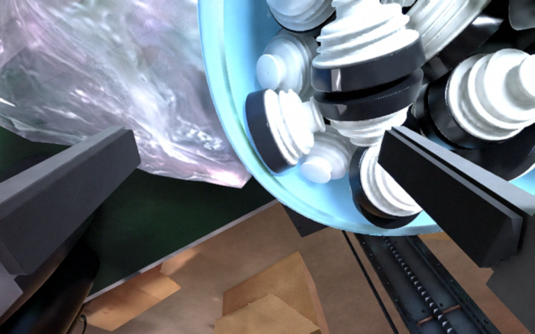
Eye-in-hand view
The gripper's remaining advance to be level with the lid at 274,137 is 3.8 in.
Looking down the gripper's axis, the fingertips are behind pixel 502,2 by 4.3 in.
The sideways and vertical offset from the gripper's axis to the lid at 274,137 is 0.4 in to the right and 1.3 in down.
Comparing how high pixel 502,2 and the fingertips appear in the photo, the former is higher.
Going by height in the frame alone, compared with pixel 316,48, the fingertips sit lower.
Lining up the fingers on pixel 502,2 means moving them 6.3 in to the right and 2.1 in up.
